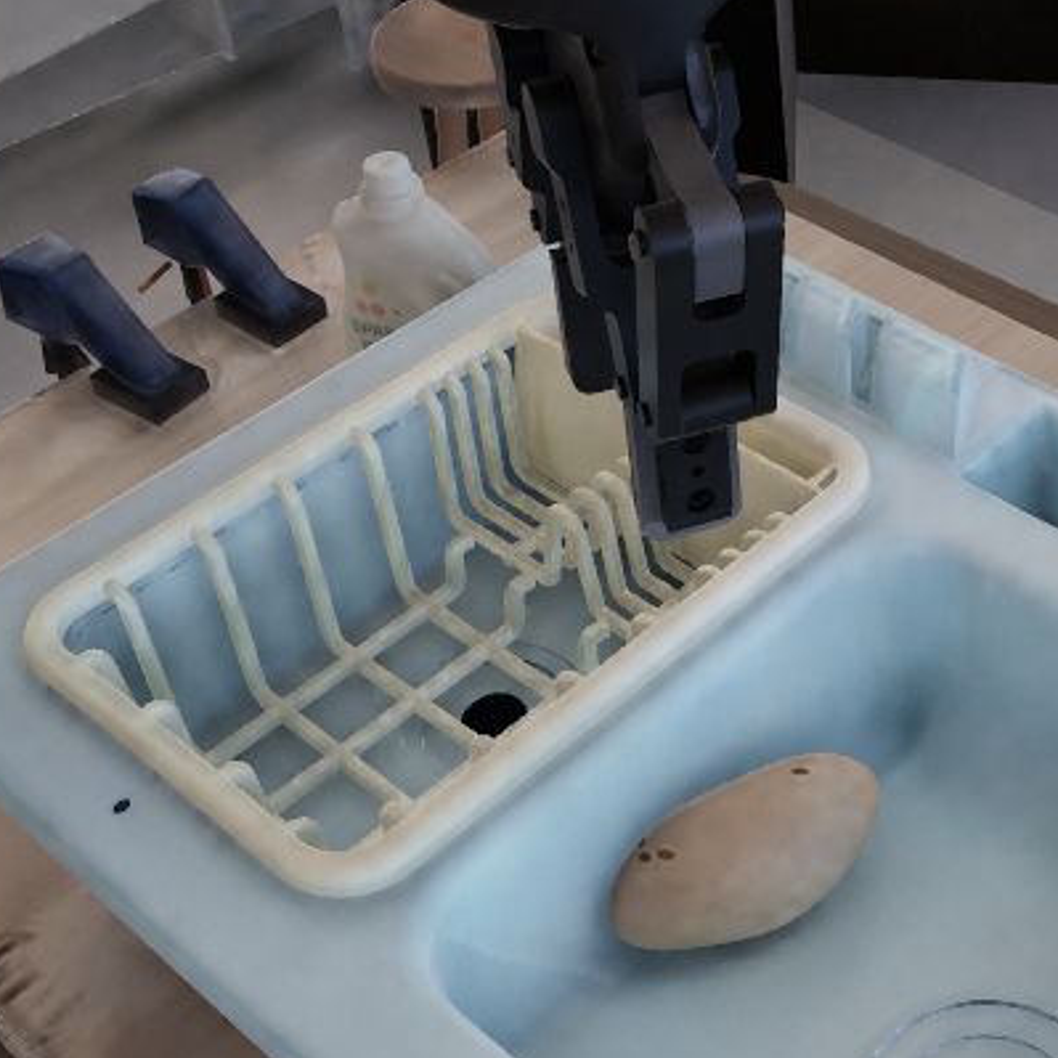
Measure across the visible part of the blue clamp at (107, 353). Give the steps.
Actual span ≈ 7.7 cm
Opposite edges: (8, 254), (169, 415)
Span in pixels = sqrt((169 - 8)^2 + (415 - 254)^2) = 228 px
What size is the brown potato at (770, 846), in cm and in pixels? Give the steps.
Actual span ≈ 7.1 cm
Opposite edges: (609, 920), (880, 797)
Span in pixels = sqrt((880 - 609)^2 + (920 - 797)^2) = 298 px
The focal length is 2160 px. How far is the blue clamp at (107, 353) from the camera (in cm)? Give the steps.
Distance from the camera = focal length * actual span / span in pixels = 2160 * 7.7 / 228 = 72.9 cm
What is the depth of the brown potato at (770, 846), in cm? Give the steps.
Distance from the camera = focal length * actual span / span in pixels = 2160 * 7.1 / 298 = 51.5 cm
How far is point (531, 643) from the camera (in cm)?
59.2
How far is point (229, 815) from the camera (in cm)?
47.3
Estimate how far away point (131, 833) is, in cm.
47.8
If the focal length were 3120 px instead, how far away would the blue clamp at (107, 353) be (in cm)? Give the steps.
Distance from the camera = focal length * actual span / span in pixels = 3120 * 7.7 / 228 = 105.4 cm
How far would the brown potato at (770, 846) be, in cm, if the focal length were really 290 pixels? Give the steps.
Distance from the camera = focal length * actual span / span in pixels = 290 * 7.1 / 298 = 6.9 cm
